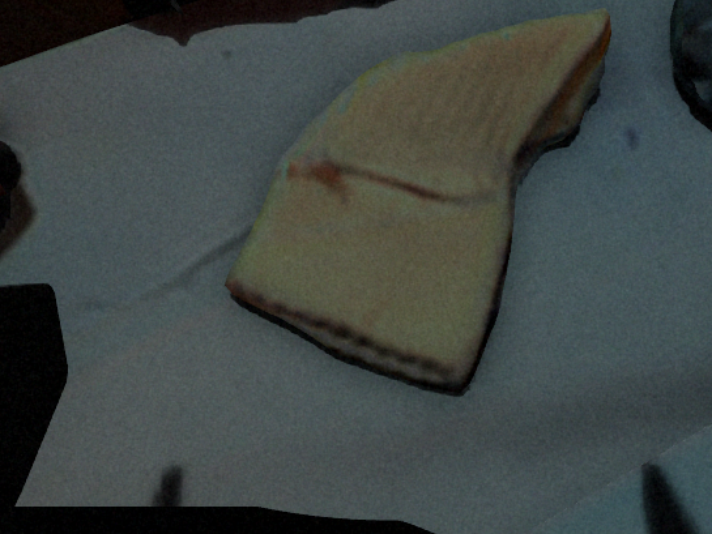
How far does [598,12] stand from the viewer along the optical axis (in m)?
0.18

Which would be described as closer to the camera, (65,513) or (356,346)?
(65,513)

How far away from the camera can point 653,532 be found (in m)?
0.14

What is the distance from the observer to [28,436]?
0.09 m

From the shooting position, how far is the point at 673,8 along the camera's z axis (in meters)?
0.19

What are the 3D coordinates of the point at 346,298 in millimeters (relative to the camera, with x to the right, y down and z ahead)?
(-2, 7, 156)

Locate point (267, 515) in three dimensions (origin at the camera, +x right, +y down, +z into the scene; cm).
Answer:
(-0.2, 0.6, 1.7)

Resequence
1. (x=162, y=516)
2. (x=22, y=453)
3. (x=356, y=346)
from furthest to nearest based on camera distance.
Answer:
(x=356, y=346)
(x=22, y=453)
(x=162, y=516)

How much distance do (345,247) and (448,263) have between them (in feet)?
0.08

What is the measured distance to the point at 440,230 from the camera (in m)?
0.16

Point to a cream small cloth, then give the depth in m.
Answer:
[395,180], 0.166 m

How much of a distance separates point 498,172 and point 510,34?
3.5 centimetres

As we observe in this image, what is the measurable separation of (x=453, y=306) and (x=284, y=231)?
0.04 metres

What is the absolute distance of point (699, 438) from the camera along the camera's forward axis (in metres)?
0.15

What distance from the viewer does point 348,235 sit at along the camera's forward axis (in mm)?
161

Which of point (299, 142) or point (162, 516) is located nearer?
point (162, 516)

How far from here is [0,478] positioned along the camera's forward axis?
0.09 metres
